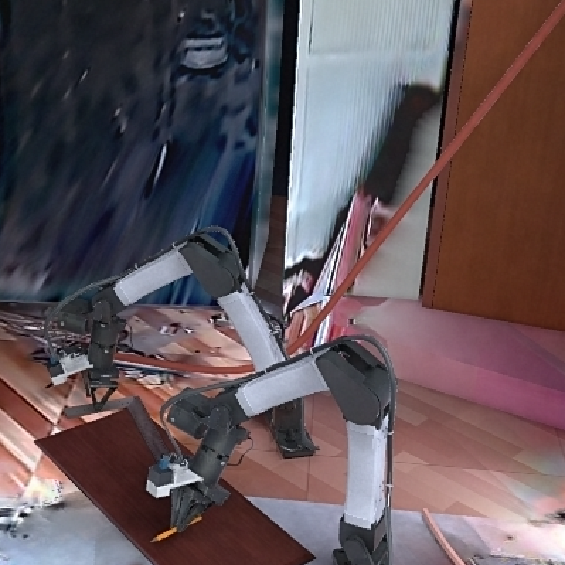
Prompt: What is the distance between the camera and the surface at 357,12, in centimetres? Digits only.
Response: 234

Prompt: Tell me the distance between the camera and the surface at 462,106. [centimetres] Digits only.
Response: 237

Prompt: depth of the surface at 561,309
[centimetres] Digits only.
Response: 249

